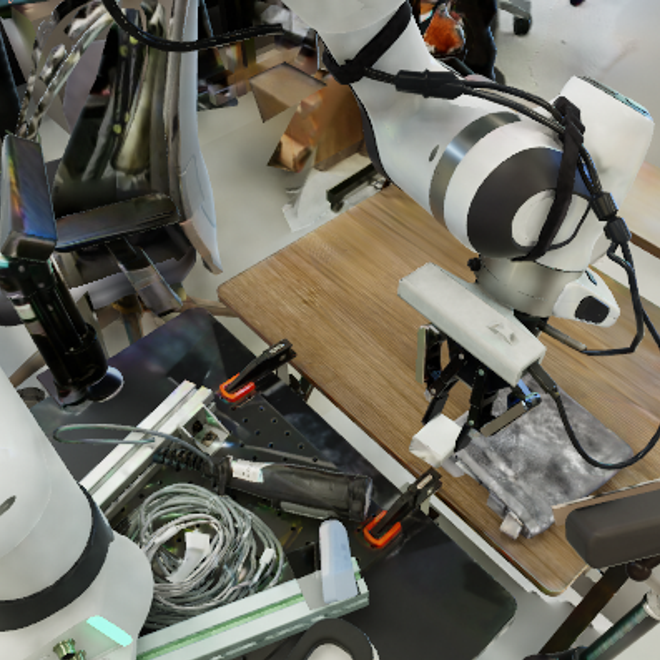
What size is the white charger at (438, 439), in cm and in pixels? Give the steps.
Actual size ≈ 5.3 cm
Edges: (420, 457), (455, 423)
Size in pixels = √((455 − 420)² + (457 − 423)²) = 49 px
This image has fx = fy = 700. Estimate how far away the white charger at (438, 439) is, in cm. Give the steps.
Distance = focal length × actual size / size in pixels = 700 × 5.3 / 49 = 75.7 cm
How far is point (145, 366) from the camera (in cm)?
93.0
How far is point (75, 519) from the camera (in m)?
0.536
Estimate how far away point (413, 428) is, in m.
0.876
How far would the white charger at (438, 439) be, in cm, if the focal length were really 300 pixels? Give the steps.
Distance = focal length × actual size / size in pixels = 300 × 5.3 / 49 = 32.4 cm
